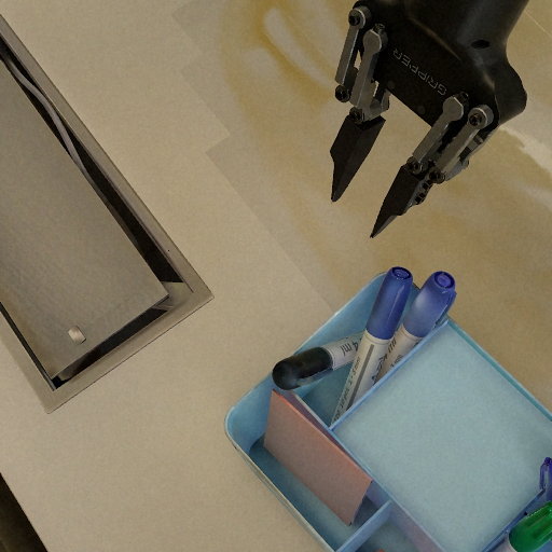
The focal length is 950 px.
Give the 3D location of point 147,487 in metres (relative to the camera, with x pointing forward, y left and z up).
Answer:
(0.633, 0.085, -0.141)

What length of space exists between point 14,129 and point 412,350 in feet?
1.216

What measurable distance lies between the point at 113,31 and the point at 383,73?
0.363 meters

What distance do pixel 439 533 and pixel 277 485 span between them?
0.136 m

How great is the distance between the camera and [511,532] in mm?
513

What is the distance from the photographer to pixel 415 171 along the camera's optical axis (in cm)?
47.7

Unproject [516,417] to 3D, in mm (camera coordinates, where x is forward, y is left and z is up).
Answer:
(537, -136, -80)

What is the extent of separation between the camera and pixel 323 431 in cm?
55.2

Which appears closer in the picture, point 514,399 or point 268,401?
point 514,399

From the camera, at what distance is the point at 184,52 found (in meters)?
0.750

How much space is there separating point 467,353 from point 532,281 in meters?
0.133

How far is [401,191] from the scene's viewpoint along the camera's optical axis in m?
0.491

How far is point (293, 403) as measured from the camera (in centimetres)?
57.4

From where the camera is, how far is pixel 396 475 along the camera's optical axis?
1.744 feet

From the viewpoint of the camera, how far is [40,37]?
76.7 centimetres

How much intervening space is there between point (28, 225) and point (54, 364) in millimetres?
110

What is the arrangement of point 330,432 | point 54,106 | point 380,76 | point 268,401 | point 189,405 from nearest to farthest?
1. point 380,76
2. point 330,432
3. point 268,401
4. point 189,405
5. point 54,106

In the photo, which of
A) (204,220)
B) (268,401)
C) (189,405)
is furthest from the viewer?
(204,220)

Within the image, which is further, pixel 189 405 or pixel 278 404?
pixel 189 405

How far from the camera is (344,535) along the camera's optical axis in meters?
0.608

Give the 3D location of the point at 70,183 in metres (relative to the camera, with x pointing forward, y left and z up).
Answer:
(0.714, 0.154, 0.069)

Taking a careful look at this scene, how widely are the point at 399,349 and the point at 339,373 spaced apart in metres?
0.085

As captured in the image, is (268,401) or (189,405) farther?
(189,405)
